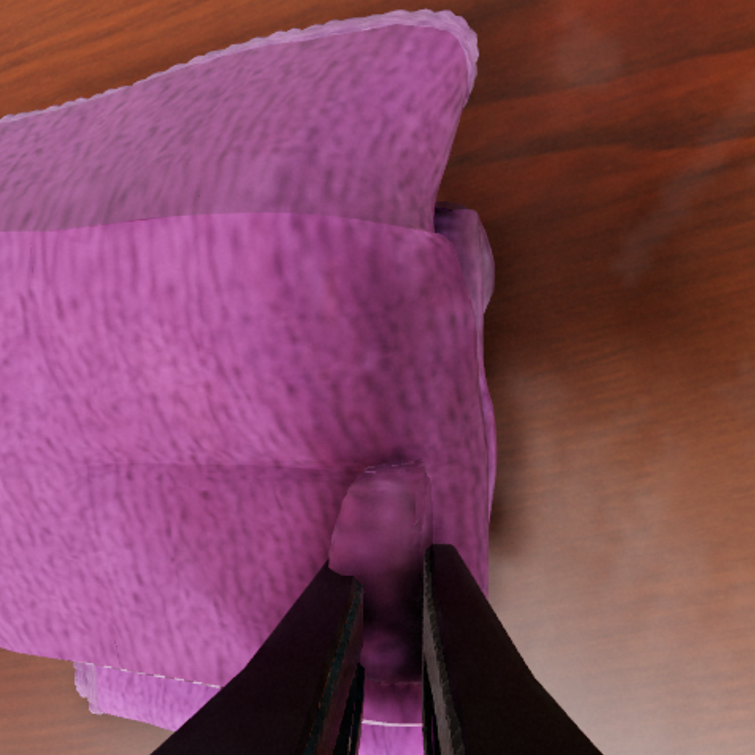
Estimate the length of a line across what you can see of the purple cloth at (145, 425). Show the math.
Physical size ≈ 10.7 cm
Edge pixels: (137, 81), (151, 675)
Size in pixels = √((151 − 137)² + (675 − 81)²) = 594 px
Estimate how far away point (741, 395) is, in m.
0.149
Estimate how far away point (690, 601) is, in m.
0.152
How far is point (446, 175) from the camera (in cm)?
16.3
